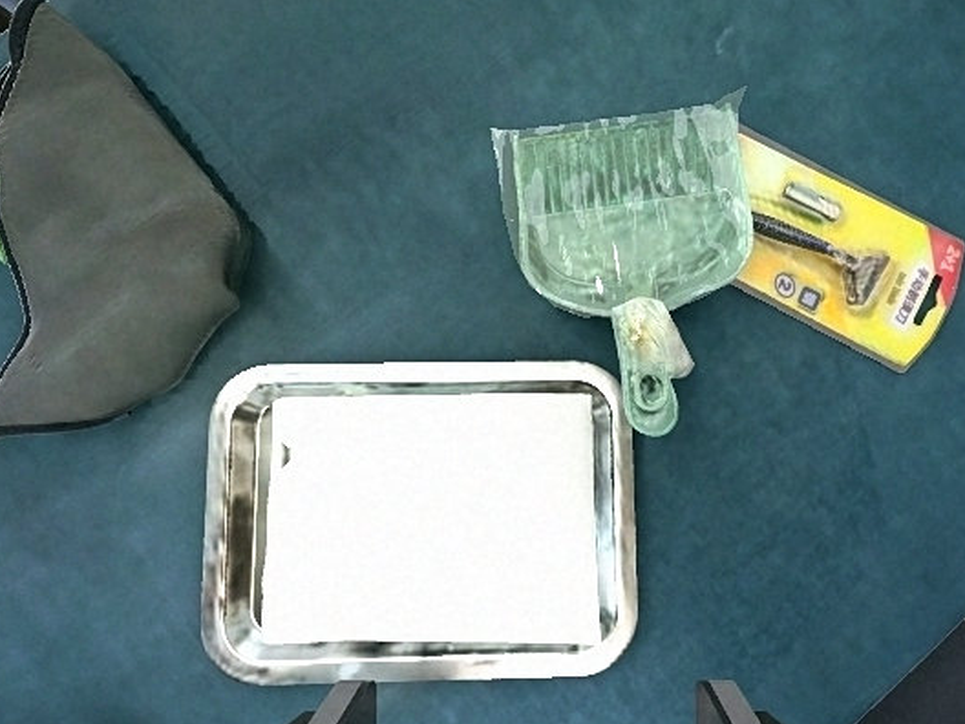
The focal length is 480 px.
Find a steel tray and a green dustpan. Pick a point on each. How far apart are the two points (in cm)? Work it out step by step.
Steel tray: at (245, 547), depth: about 29.9 cm
Green dustpan: at (644, 196), depth: about 29.5 cm
Offset in the image plane: about 32.7 cm
Depth offset = 29.9 - 29.5 = 0.4 cm
Distance = sqrt(offset in the image plane^2 + depth offset^2) = sqrt(32.7^2 + 0.4^2) = 32.7 cm
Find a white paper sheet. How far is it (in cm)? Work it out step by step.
Position in the image: (349, 494)
Edge pixels: (267, 519), (595, 519)
Size in pixels = 595 - 267 = 328 px
Physical size: about 20.6 cm
Depth = focal length * physical size / size in pixels = 480 * 20.6 / 328 = 30.1 cm
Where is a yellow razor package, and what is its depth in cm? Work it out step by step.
Position in the image: (861, 258)
Edge pixels: (791, 315), (859, 186)
Size in pixels = sqrt((859 - 791)^2 + (315 - 186)^2) = 146 px
Physical size: about 10.3 cm
Depth = focal length * physical size / size in pixels = 480 * 10.3 / 146 = 33.9 cm
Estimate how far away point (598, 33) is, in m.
0.339
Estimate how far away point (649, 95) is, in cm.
33.6
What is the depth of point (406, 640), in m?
0.294
